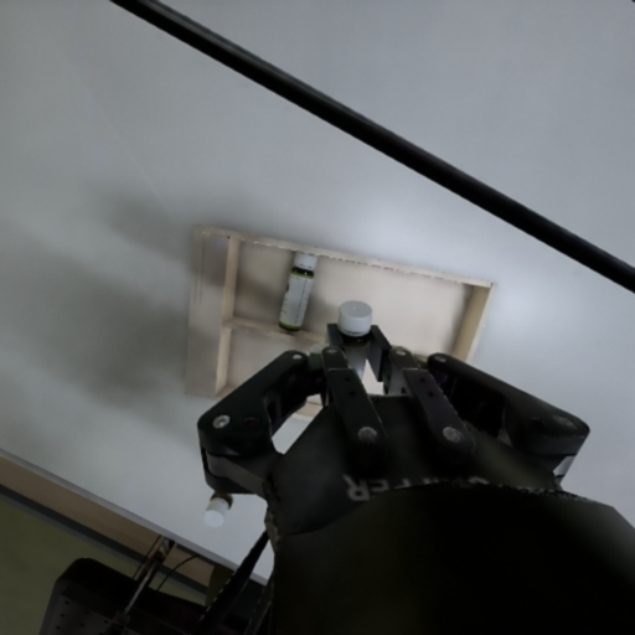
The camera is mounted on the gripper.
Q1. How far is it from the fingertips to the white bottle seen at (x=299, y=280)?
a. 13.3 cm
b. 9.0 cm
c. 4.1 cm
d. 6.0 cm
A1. b

